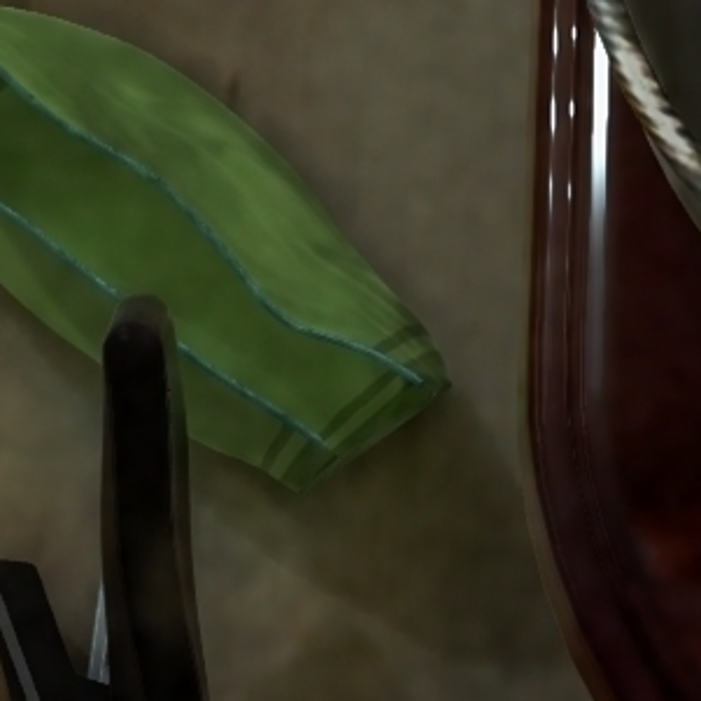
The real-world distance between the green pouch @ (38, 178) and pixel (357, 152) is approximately 0.09 m.
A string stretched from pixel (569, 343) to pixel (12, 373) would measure 0.21 m.
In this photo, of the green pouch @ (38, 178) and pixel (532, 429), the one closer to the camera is pixel (532, 429).
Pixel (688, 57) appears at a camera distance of 1.04 m.
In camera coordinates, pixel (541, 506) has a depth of 1.05 m.
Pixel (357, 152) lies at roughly 1.24 m from the camera.
